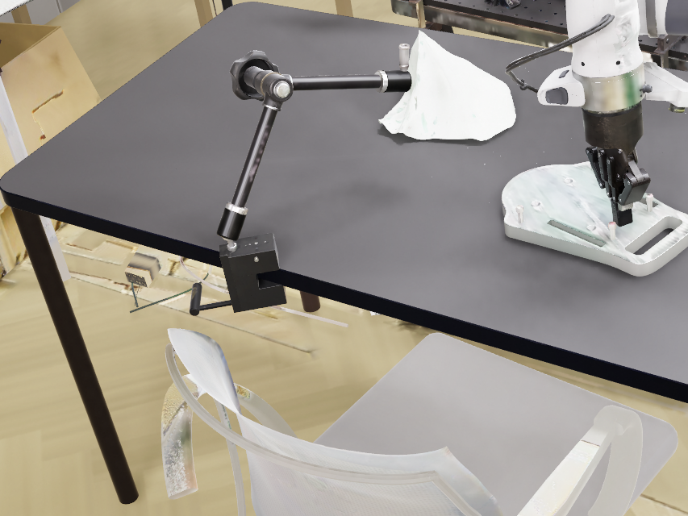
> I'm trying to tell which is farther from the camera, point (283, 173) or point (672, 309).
point (283, 173)
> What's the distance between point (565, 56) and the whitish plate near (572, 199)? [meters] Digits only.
0.45
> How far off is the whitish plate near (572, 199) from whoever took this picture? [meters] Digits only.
1.94
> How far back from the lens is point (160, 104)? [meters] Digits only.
2.39
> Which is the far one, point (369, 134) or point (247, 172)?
point (369, 134)
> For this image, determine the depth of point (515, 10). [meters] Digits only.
2.43
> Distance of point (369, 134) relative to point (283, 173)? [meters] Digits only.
0.16
